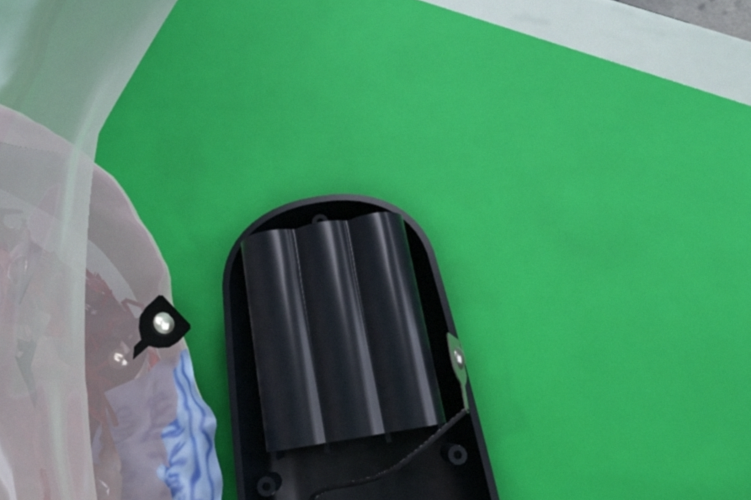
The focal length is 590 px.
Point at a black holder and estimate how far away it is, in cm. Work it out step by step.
Pixel: (319, 444)
Edge pixels: (229, 392), (468, 379)
Span in pixels = √((468 − 229)² + (392 − 379)²) = 239 px
True span ≈ 5.7 cm
Depth = focal length × true span / span in pixels = 590 × 5.7 / 239 = 14.1 cm
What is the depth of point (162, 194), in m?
0.181
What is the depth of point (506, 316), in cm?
16.6
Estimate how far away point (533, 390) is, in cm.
16.0
